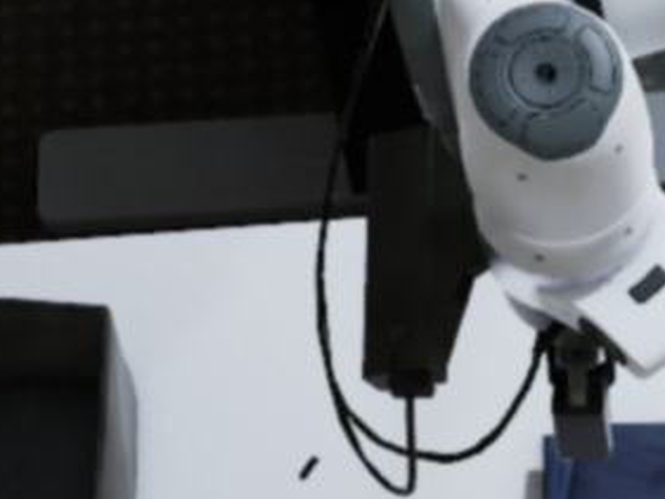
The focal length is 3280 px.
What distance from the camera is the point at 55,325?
1.96 metres

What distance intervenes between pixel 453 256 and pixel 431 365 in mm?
57

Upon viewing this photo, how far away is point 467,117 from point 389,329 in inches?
6.89

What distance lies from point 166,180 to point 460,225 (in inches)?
50.23

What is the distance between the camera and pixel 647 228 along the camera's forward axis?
5.111 feet

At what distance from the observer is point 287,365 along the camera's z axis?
2.05 meters

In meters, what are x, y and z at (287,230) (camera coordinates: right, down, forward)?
(-0.029, -0.012, 2.084)

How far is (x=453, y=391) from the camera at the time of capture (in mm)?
2031

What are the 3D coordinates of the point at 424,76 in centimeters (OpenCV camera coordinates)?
(4.3, -8.0, 152.3)

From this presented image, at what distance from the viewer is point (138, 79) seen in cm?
302.9

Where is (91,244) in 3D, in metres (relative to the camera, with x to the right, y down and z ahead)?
(-0.154, -0.003, 2.092)

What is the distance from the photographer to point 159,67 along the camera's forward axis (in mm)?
3032

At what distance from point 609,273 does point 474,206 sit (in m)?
0.07

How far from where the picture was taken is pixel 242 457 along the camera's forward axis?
6.646ft

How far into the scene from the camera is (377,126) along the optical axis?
8.963 feet

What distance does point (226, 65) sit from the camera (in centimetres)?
302.7
